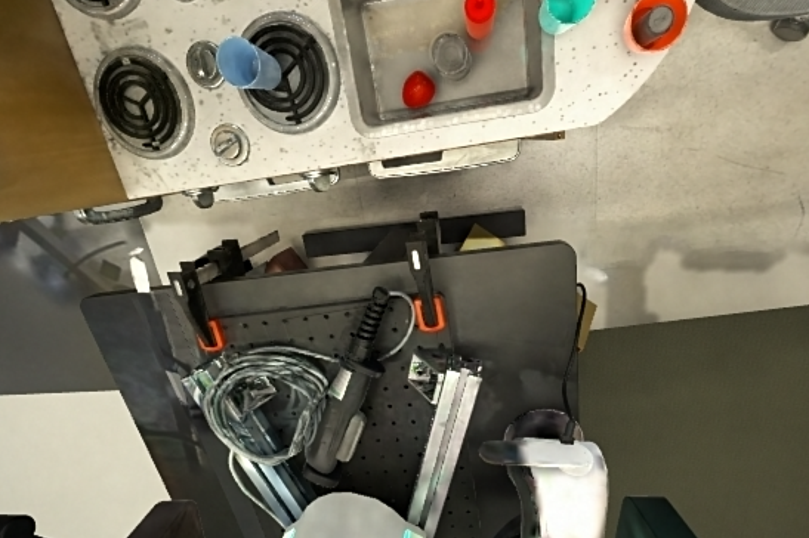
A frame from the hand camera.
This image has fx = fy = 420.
closer to gripper tips (the dark grey cylindrical handle located at (x=327, y=429), the headset located at (x=547, y=470)): the headset
the spot at (x=330, y=460) along-axis offset from the jaw tips: 13.7 in
the spot at (x=574, y=274) sideways distance from gripper: right by 6.2 in
